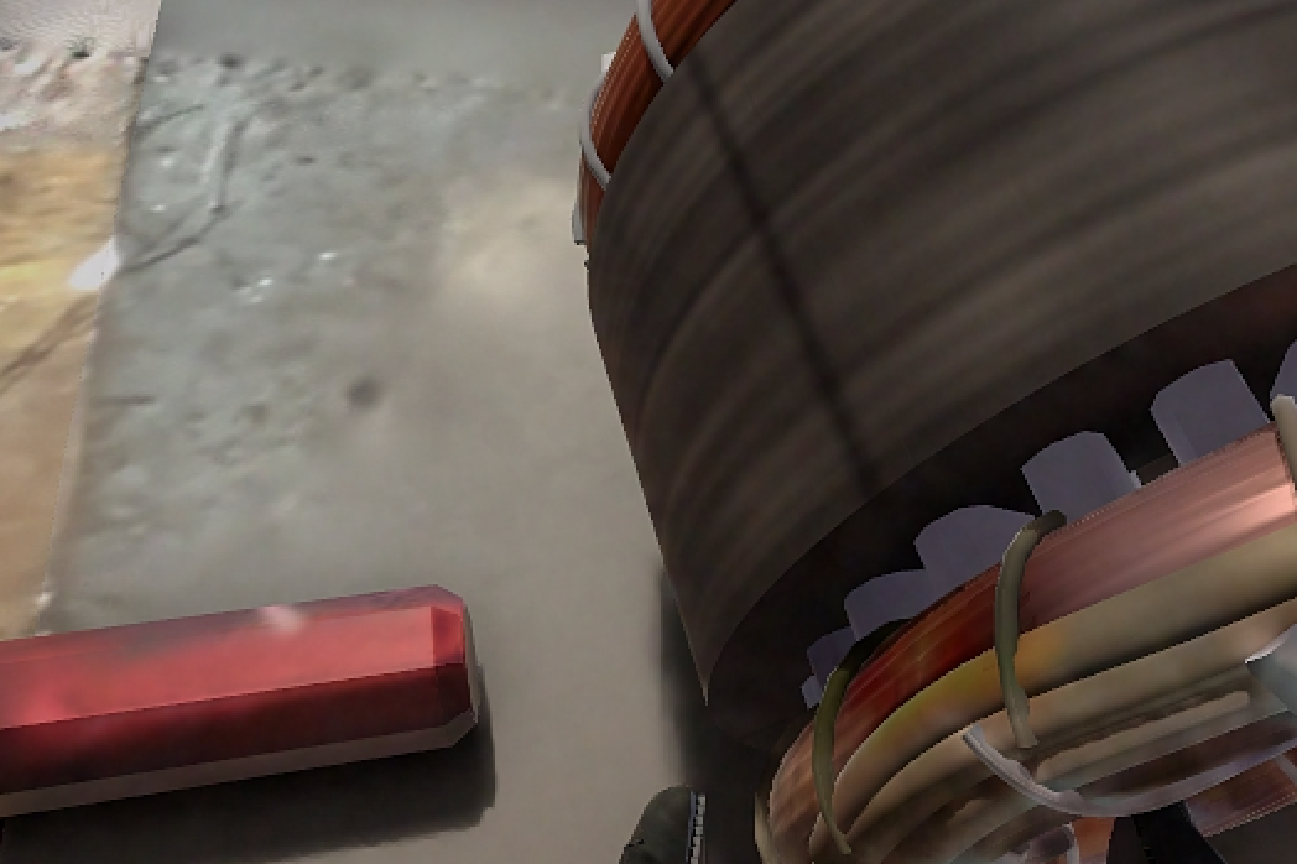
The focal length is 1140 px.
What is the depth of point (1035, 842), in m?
0.082
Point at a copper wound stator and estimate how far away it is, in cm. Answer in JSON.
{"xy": [1013, 271], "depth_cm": 7.9}
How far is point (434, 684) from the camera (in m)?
0.140
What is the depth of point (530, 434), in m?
0.181
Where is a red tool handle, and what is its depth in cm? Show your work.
Position in the image: (174, 696)
Opposite edges: (143, 621), (168, 791)
Size in the image = √((168 − 143)² + (791 − 621)²) = 172 px
True size ≈ 2.1 cm
Depth = focal length × true size ÷ size in the image = 1140 × 2.1 ÷ 172 = 13.9 cm
